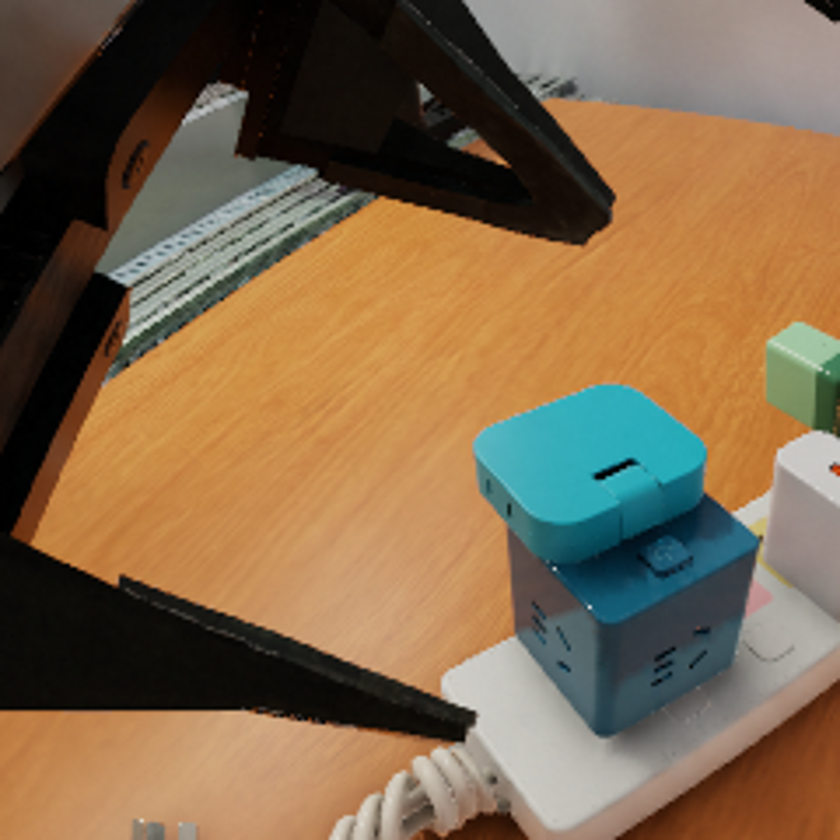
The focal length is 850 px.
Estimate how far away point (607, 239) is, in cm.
61.4
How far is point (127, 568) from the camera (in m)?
0.401
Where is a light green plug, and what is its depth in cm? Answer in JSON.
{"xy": [813, 404], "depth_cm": 36.2}
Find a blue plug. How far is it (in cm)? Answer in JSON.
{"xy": [593, 642], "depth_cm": 24.2}
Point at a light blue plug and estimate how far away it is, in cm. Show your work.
Position in the image: (568, 463)
Opposite edges: (497, 510), (685, 427)
Apparent size = √((685 − 497)² + (510 − 427)²) = 206 px
Physical size ≈ 6.7 cm
Depth = focal length × physical size / apparent size = 850 × 6.7 / 206 = 27.6 cm
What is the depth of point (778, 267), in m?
0.559
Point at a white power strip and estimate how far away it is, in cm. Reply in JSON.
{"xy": [505, 684], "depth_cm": 29.2}
